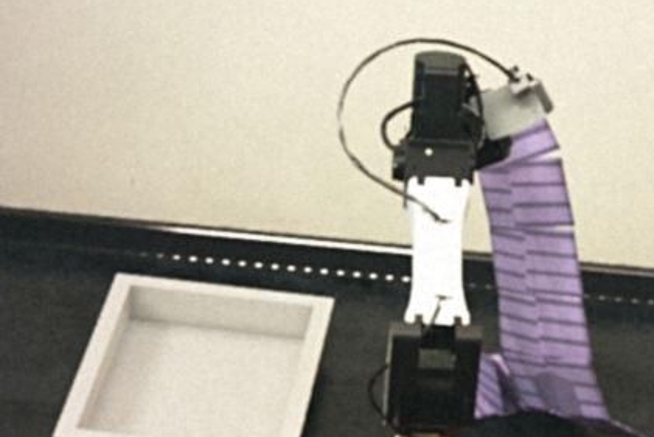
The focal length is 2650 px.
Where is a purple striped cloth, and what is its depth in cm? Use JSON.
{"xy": [527, 255], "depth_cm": 310.9}
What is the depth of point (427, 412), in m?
2.657
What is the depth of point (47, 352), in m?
3.342
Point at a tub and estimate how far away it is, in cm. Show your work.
Position in the image: (194, 367)
Edge pixels: (79, 371), (309, 398)
Apparent span = √((309 - 79)² + (398 - 371)²) = 232 px
True span ≈ 28.0 cm
Depth = focal length × true span / apparent span = 2650 × 28.0 / 232 = 319.8 cm
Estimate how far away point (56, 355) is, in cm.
333.8
